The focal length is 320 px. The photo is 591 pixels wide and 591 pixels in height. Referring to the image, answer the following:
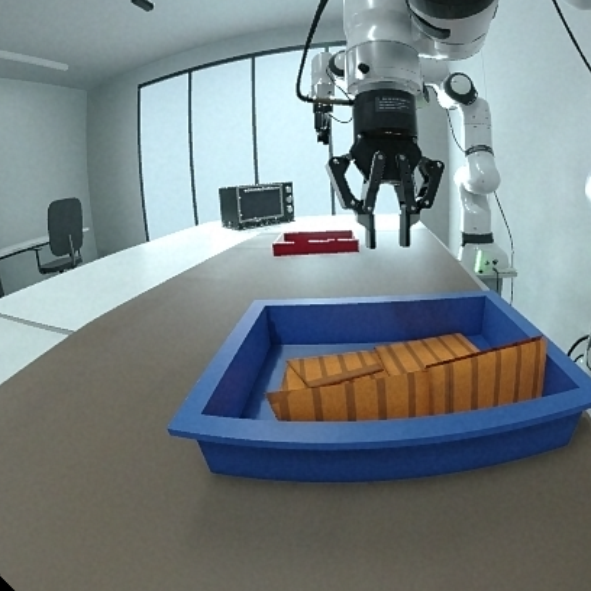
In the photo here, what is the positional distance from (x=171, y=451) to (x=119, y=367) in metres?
0.218

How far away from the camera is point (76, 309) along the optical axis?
0.671 m

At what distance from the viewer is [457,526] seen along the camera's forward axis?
0.178 metres

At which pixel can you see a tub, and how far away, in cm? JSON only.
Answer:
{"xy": [242, 428], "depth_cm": 23.0}

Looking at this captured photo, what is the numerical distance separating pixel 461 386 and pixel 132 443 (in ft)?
1.098

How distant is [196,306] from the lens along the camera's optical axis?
673 mm

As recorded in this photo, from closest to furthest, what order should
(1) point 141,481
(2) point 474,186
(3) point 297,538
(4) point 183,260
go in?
(3) point 297,538
(1) point 141,481
(2) point 474,186
(4) point 183,260

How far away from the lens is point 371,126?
28.6 centimetres

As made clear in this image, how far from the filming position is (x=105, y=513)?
20.8cm

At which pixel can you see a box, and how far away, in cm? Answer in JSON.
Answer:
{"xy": [310, 246], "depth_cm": 102.2}

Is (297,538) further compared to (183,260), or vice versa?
(183,260)

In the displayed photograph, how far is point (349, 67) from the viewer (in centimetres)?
28.1

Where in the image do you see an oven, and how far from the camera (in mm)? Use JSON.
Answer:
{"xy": [280, 206], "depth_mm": 1730}

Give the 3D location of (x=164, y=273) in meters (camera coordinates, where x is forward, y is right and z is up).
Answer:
(0.948, -0.411, 0.061)

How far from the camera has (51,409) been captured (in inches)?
13.28

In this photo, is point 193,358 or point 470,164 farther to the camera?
point 470,164

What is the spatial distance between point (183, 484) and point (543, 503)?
30.7 centimetres

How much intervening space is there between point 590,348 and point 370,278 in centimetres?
51.5

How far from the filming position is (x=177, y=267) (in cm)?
100.7

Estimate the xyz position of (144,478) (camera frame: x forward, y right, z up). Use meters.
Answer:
(0.253, -0.150, -0.176)
